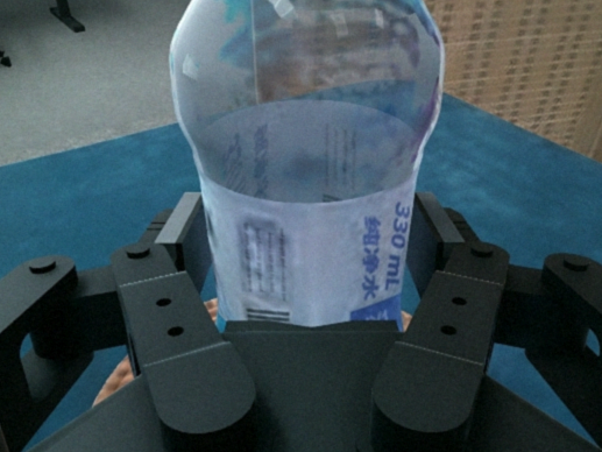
The range from the camera to the spot at (225, 315) is 141 mm.
Depth-wise, of the spot at (420, 288) and the spot at (77, 303), the nearer is the spot at (77, 303).
The spot at (287, 255) appears at a camera distance of 113 mm.
The spot at (516, 410) is at a depth of 71 mm.
By my estimate, the spot at (283, 431) is 68 mm from the camera.
